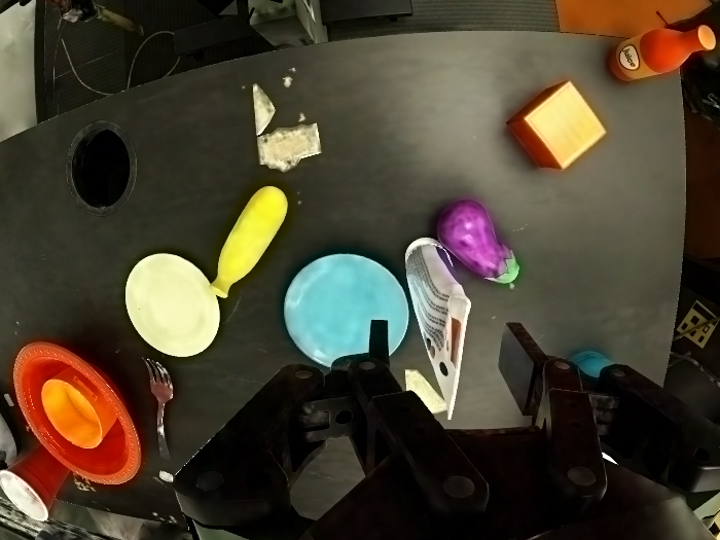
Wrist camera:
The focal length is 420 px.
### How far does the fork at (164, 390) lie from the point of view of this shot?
Roughly 37.3 cm.

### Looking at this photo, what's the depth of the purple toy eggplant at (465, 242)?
It's roughly 28.2 cm from the lens.

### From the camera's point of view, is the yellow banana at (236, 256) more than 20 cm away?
yes

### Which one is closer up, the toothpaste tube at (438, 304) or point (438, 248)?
The toothpaste tube at (438, 304) sits closer.

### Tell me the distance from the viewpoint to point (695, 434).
7.7 cm from the camera.

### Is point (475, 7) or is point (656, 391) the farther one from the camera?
Point (475, 7) is further.

